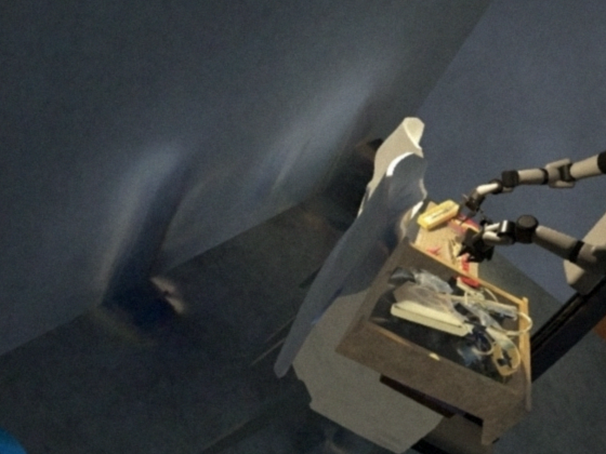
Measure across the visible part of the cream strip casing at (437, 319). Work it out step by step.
True size ≈ 18.6 cm
Opposite edges: (392, 305), (468, 330)
Size in the image = √((468 − 392)² + (330 − 305)²) = 80 px
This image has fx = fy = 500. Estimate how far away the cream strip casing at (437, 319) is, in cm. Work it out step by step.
Distance from the camera = focal length × true size ÷ size in the image = 500 × 18.6 ÷ 80 = 116.2 cm
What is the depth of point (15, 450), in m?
0.681
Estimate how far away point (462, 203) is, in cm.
178.9
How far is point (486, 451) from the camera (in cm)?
173.3
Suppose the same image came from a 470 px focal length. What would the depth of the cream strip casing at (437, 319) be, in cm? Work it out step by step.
Distance from the camera = focal length × true size ÷ size in the image = 470 × 18.6 ÷ 80 = 109.3 cm
